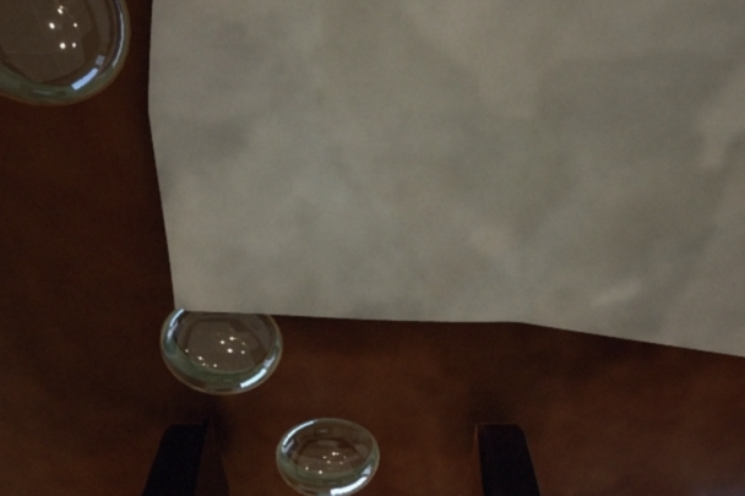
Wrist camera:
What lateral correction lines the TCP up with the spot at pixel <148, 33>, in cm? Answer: Left 2.1 centimeters
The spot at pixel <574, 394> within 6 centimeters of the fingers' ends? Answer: Yes
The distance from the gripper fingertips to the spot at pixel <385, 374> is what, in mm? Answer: 15 millimeters
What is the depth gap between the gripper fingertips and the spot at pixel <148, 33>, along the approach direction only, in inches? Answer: 0.2 inches
